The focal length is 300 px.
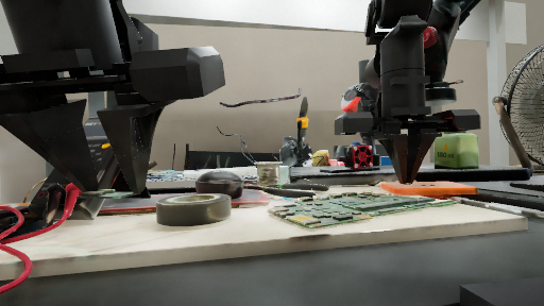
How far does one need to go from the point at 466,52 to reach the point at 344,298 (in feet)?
6.355

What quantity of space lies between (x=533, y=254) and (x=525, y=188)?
25.5 cm

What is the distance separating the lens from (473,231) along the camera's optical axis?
0.778 feet

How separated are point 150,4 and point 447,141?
70.4cm

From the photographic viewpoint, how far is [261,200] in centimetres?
34.4

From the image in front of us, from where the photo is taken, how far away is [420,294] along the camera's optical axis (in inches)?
5.67

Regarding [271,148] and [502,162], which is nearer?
[502,162]

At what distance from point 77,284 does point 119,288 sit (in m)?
0.028

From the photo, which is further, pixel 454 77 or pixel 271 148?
pixel 454 77

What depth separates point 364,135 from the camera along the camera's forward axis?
0.703 metres

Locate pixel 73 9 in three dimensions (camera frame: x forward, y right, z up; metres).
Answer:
(0.171, -0.113, 0.082)

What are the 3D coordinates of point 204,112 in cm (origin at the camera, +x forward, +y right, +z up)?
(140.4, -31.7, 19.2)

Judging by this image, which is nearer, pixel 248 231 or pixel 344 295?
pixel 344 295

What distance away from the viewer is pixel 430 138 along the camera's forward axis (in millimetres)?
398

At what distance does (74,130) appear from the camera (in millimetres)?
224

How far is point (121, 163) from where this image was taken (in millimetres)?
205

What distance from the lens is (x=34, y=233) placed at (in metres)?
0.222
